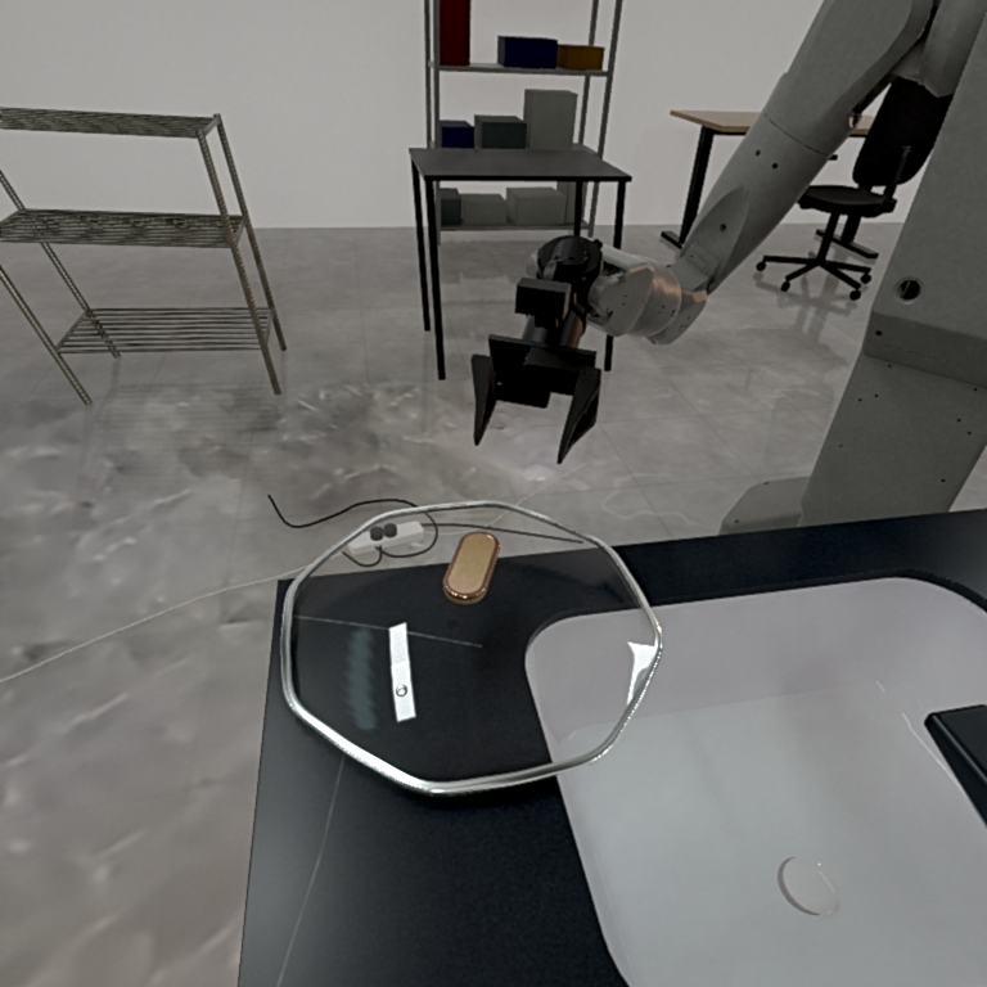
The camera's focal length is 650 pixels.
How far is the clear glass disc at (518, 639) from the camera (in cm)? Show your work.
Actual size ~ 30.1 cm
Opposite edges: (282, 673), (656, 620)
Size in pixels = sqrt((656 - 282)**2 + (673 - 620)**2) = 378 px
Depth = focal length * actual size / size in pixels = 650 * 30.1 / 378 = 51.8 cm
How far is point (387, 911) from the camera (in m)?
0.38
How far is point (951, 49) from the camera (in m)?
0.71
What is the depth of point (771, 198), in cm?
90.3
